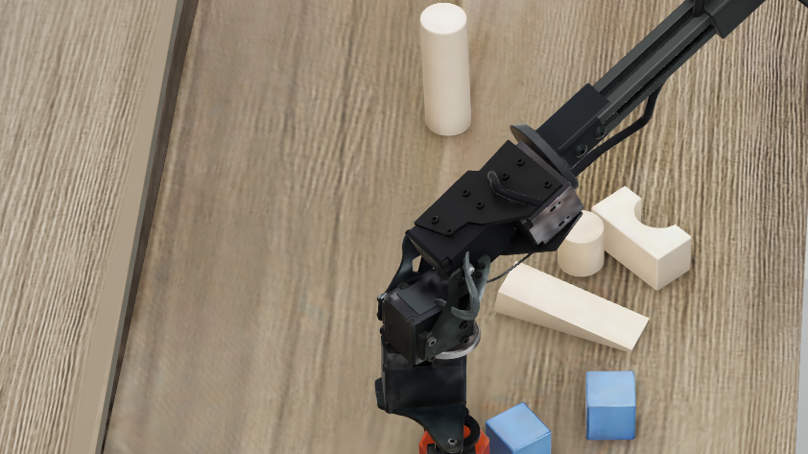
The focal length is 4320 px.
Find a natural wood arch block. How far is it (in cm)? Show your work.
Position in the image: (657, 254)
Endpoints: (597, 204), (685, 272)
Size in pixels = sqrt((685 - 597)^2 + (272 - 204)^2) = 111 px
Actual size ≈ 6.9 cm
Distance = focal length * actual size / size in pixels = 4320 * 6.9 / 111 = 268.5 cm
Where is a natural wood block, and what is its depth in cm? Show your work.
Position in the image: (567, 305)
Endpoints: (502, 285), (644, 329)
Size in pixels = sqrt((644 - 502)^2 + (329 - 285)^2) = 149 px
Actual size ≈ 9.1 cm
Distance = focal length * actual size / size in pixels = 4320 * 9.1 / 149 = 263.8 cm
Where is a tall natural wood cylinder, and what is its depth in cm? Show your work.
Position in the image: (449, 25)
Endpoints: (423, 70), (469, 68)
Size in pixels = sqrt((469 - 423)^2 + (70 - 68)^2) = 46 px
Actual size ≈ 2.9 cm
Distance = focal length * actual size / size in pixels = 4320 * 2.9 / 46 = 272.3 cm
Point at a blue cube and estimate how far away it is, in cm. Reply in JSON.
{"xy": [513, 435], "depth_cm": 253.8}
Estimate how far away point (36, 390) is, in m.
2.417
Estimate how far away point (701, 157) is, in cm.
274.9
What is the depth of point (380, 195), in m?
2.720
